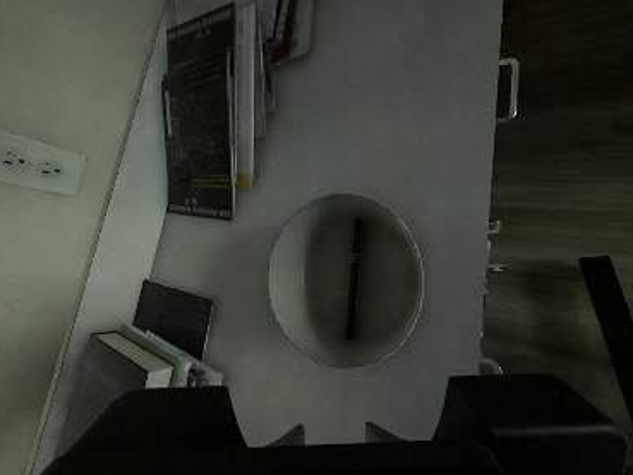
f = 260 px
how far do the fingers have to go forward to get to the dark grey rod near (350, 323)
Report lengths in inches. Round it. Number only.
6
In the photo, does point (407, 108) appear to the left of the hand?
no
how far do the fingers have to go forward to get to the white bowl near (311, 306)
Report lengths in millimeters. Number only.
188
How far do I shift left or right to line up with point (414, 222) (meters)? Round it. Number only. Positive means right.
+0.10
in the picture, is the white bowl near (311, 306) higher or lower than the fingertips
higher
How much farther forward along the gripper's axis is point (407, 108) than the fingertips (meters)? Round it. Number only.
0.24
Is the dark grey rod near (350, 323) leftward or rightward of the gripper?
right
